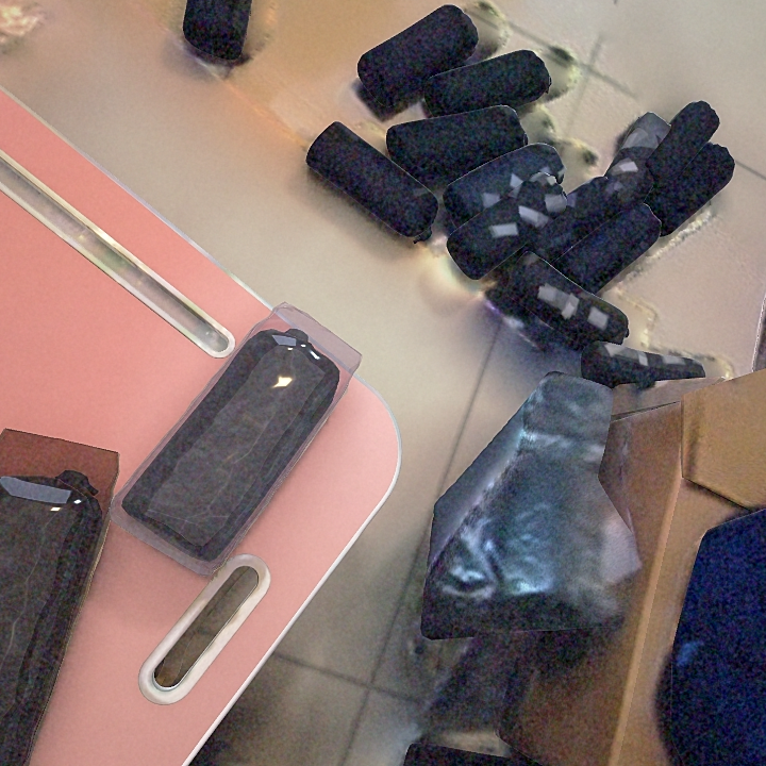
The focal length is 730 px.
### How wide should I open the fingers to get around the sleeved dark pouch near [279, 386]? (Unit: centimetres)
Around 7.8 cm across.

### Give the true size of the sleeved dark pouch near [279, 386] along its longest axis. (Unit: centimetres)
17.8 cm or so.

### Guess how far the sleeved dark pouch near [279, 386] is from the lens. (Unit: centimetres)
The sleeved dark pouch near [279, 386] sits about 47.5 cm away.

